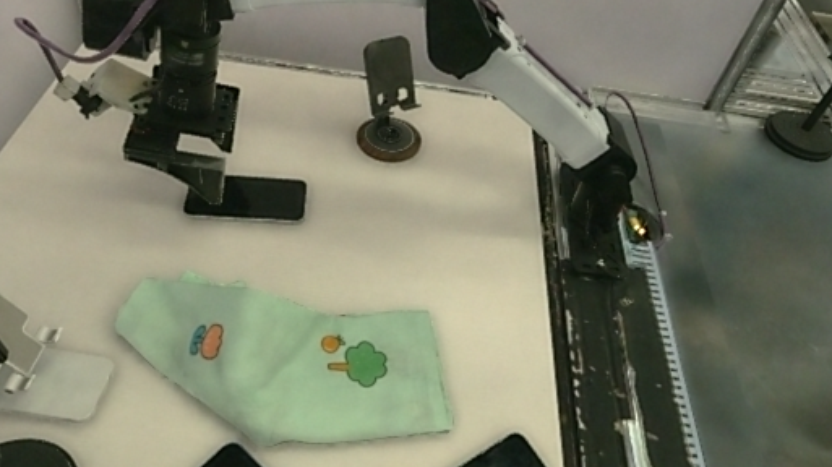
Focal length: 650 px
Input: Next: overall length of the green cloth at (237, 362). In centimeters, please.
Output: Approx. 33.0 cm.
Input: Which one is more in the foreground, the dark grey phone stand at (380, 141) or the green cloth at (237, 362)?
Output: The green cloth.
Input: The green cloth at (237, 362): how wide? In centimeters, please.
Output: Approx. 14.0 cm.
